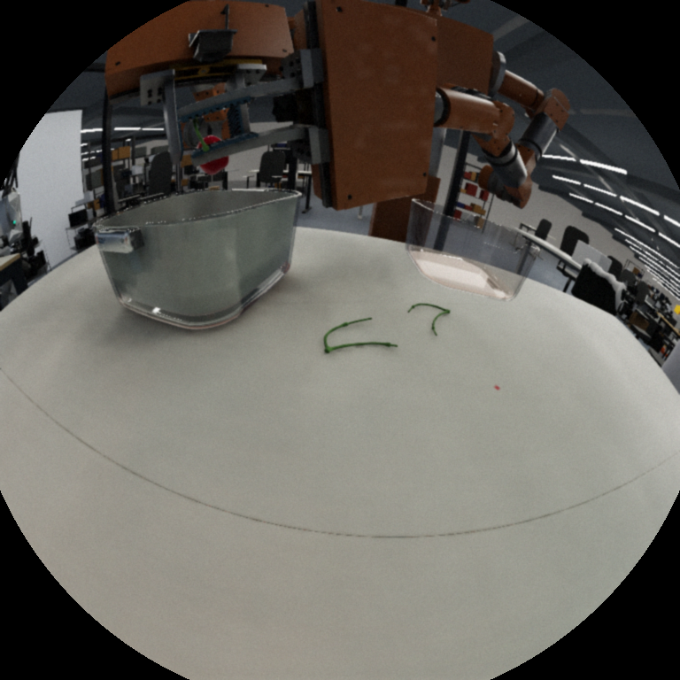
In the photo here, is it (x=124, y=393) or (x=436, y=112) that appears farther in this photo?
(x=436, y=112)

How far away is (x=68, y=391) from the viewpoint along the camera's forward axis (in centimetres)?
9.2

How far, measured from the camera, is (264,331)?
16.3 centimetres

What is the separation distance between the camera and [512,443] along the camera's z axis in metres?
0.113

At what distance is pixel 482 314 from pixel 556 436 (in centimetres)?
14.1

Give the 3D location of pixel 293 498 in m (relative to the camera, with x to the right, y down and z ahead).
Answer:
(-0.018, 0.061, 0.085)

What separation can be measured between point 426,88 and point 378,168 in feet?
0.254

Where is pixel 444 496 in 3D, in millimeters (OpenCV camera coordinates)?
(45, 67, 90)

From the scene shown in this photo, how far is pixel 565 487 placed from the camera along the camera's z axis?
0.087 metres

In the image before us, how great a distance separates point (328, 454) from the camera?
103 mm

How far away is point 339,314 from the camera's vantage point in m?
0.190

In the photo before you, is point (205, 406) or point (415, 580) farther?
point (205, 406)

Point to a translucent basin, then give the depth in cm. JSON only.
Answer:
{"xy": [215, 268], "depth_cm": 12.8}

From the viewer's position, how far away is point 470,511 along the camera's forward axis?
84mm

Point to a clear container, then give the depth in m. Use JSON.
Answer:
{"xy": [475, 240], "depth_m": 0.210}

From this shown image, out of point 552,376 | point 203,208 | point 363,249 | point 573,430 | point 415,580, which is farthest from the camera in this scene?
point 363,249

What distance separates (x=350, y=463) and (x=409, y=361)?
0.261 ft

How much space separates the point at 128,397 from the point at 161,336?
5.4 centimetres

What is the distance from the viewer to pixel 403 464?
10.2cm
